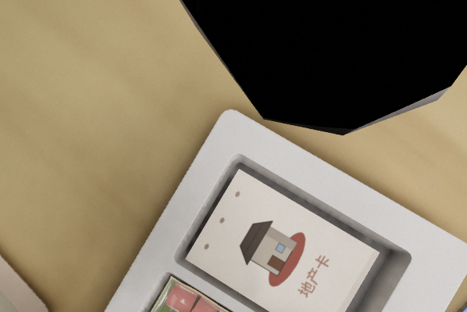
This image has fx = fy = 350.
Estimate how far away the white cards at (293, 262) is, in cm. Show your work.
True size ≈ 6.5 cm
Endpoints: (211, 214), (352, 298)
Apparent size = √((352 − 211)² + (298 − 214)²) = 164 px
Distance = focal length × true size ÷ apparent size = 350 × 6.5 ÷ 164 = 13.9 cm
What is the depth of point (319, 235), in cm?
14.0
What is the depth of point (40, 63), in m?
0.165
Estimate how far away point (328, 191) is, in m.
0.138
